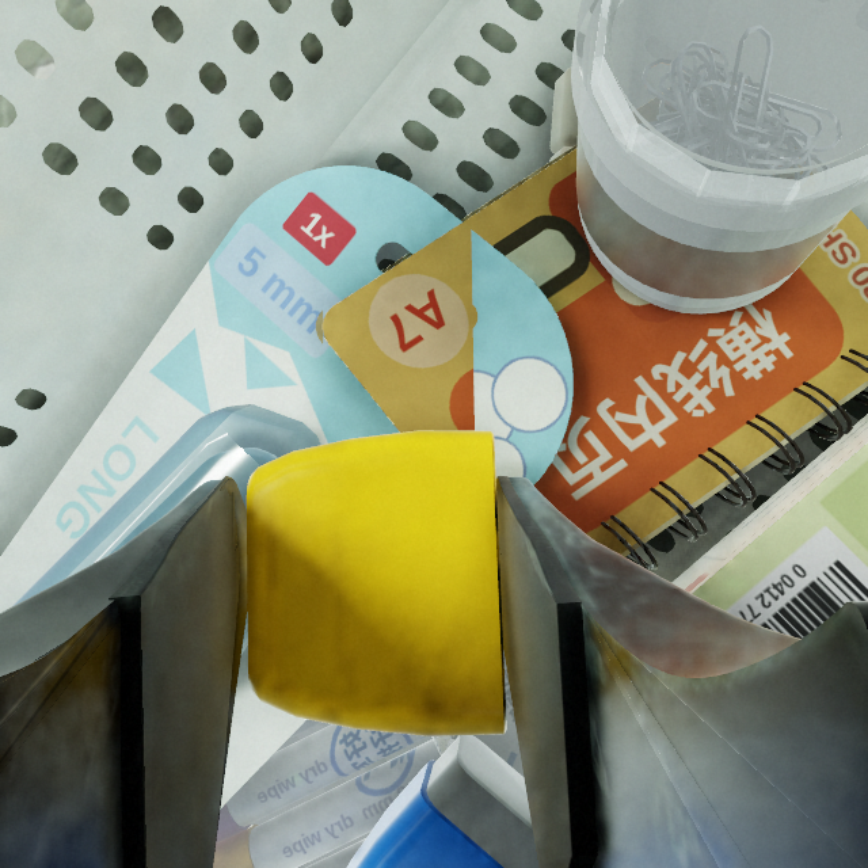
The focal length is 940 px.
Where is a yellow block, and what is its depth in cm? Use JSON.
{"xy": [419, 653], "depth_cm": 13.5}
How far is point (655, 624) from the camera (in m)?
0.082
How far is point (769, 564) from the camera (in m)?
0.152
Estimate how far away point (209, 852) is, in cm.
12.1
